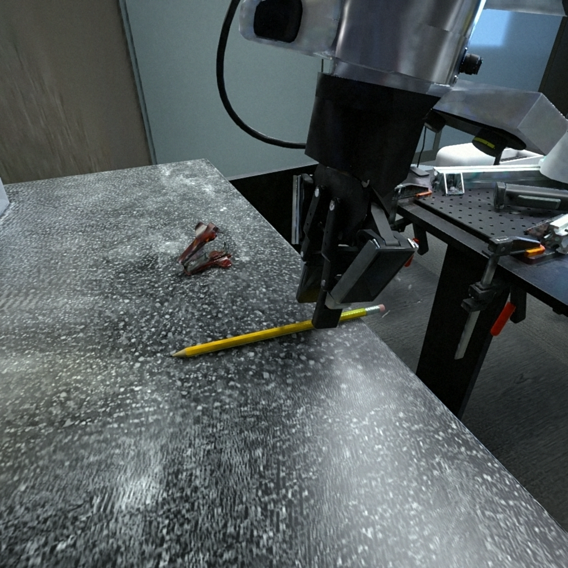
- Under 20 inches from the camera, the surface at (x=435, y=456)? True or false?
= true
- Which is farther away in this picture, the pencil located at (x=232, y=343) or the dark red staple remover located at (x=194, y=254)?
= dark red staple remover
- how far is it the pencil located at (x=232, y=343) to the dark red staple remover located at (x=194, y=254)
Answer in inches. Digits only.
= 5.1
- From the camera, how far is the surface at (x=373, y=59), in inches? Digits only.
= 7.7
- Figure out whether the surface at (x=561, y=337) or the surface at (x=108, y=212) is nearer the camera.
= surface at (x=108, y=212)
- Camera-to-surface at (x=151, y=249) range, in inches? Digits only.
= 17.8
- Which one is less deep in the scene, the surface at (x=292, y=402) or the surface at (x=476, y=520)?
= surface at (x=476, y=520)
